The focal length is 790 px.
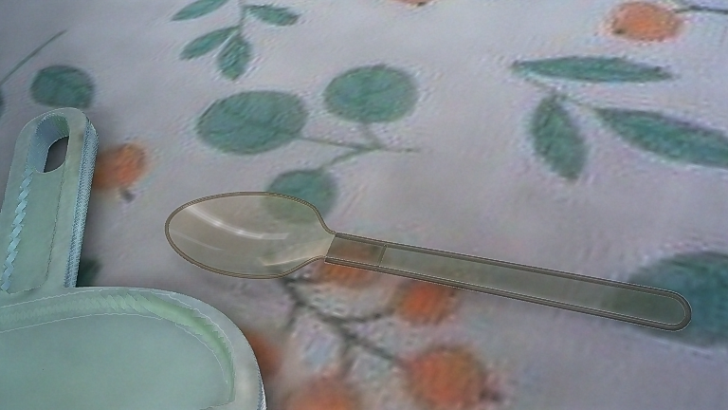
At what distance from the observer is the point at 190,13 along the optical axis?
0.979 ft

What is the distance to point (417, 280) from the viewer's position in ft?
0.647

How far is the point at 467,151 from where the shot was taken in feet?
0.744

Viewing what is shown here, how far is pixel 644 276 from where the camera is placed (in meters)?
0.189

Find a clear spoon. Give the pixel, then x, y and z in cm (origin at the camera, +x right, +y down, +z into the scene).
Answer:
(241, 230), at (-3.3, 0.7, 21.4)

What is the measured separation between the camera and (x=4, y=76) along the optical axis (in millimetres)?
285

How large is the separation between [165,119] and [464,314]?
0.123 metres

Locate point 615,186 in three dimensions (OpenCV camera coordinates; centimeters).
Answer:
(6.7, -0.5, 21.0)

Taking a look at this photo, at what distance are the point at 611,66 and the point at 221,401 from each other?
0.155m

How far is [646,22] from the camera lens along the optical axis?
25.8 cm

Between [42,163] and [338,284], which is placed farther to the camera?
[42,163]

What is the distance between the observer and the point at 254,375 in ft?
0.561

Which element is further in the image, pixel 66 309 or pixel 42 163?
pixel 42 163

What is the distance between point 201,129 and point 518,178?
0.101 metres

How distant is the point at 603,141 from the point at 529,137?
0.067ft

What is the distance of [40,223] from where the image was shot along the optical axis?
22.0cm

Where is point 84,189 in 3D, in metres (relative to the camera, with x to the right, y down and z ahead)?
(-0.081, -0.005, 0.230)

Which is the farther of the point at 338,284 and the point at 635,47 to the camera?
the point at 635,47
